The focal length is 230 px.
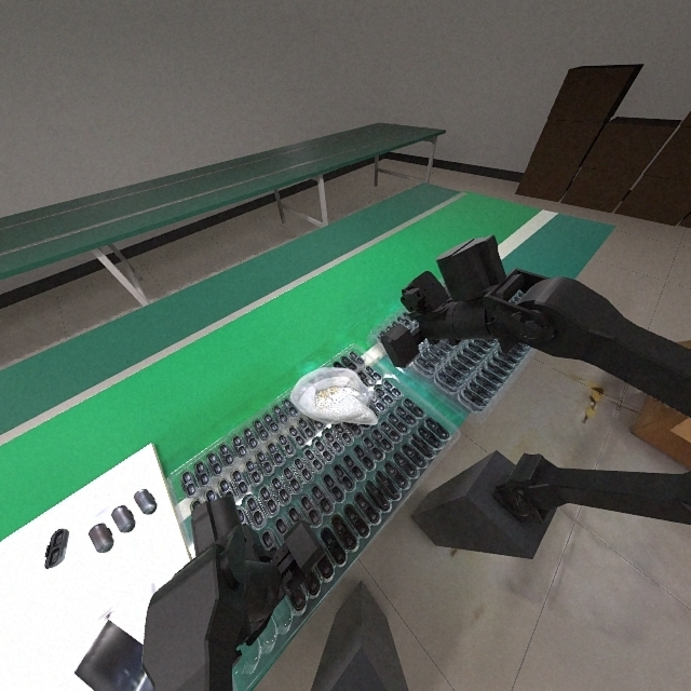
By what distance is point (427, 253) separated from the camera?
113.8cm

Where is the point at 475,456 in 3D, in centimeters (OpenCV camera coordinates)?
(69.6, 59.2, 125.3)

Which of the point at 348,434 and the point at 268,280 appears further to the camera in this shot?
the point at 268,280

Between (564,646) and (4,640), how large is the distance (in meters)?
1.56

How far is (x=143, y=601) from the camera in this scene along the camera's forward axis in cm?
43.0

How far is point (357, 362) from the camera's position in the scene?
0.73 metres

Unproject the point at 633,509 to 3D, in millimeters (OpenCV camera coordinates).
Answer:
(359, 204, 292)

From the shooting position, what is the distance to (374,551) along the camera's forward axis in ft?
3.39

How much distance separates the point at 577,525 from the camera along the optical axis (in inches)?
41.48

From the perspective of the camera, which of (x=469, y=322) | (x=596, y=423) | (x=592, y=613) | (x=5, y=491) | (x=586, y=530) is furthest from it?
(x=596, y=423)

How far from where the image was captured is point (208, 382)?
0.74m

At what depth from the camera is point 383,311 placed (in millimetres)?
897

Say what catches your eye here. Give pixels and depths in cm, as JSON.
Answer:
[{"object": "tray", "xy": [449, 394], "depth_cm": 62.2}, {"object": "translucent white bag", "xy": [352, 405], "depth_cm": 59.8}]

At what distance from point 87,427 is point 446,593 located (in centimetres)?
140.0

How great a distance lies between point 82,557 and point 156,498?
14.3 cm

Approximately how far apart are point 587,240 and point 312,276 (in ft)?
4.39

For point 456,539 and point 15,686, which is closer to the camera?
point 15,686

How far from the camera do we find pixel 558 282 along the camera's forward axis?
0.814 feet
